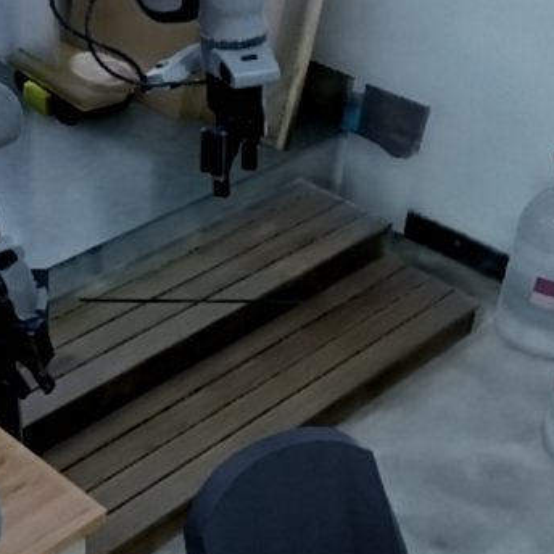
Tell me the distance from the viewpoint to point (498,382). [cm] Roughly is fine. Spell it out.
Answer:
Three hundred seventeen centimetres
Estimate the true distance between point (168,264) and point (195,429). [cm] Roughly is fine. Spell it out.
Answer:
Fifty-eight centimetres
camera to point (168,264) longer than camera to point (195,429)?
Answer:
Yes
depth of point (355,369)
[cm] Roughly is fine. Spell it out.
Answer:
Two hundred ninety-nine centimetres
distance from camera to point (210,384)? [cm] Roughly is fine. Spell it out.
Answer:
Two hundred eighty-nine centimetres
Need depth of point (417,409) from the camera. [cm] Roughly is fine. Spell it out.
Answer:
Three hundred three centimetres
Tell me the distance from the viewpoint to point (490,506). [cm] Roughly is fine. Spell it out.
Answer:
Two hundred seventy-five centimetres
